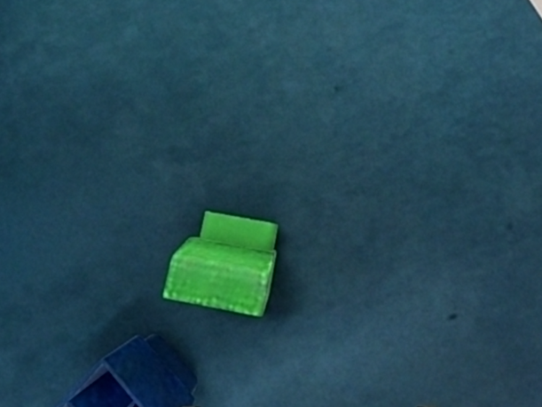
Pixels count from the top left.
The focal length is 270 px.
How wide does the hand have to open to take the green toy block at pixel (223, 266)?
6.3 centimeters
What distance is the green toy block at pixel (223, 266) from the camera at?
16.5 centimeters
